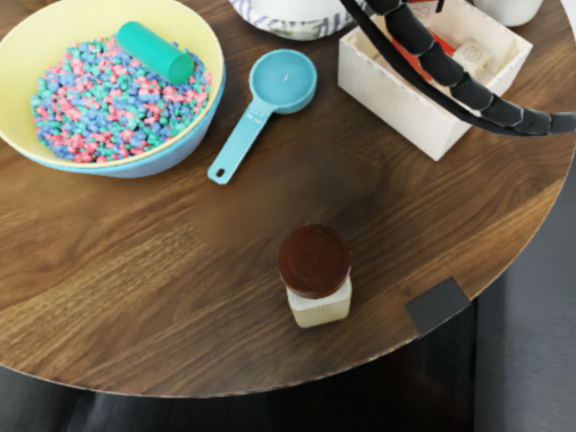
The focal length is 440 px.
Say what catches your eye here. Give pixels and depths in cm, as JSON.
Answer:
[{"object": "yellow bowl", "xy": [42, 42], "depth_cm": 41.2}]

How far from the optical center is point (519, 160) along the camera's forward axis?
15.46 inches

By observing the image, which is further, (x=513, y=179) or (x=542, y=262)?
(x=542, y=262)

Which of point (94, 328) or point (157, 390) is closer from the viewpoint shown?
point (157, 390)

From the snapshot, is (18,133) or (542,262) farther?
(542,262)

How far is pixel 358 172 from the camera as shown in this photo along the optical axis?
15.88 inches

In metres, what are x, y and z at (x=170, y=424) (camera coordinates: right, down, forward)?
(-0.301, 0.575, 1.330)

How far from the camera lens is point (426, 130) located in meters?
0.38

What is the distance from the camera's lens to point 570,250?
3.266 feet

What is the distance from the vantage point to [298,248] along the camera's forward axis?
269 millimetres

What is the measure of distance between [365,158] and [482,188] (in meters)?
0.12

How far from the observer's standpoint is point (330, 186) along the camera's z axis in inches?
15.76

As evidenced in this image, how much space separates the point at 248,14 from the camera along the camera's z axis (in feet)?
1.43

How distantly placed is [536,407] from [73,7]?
3.469 ft

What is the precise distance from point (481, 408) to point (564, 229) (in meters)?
0.51

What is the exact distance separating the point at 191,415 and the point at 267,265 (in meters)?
1.11

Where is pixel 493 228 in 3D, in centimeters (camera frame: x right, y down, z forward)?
(18.9, 1.1, 36.9)

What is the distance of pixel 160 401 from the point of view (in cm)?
135.7
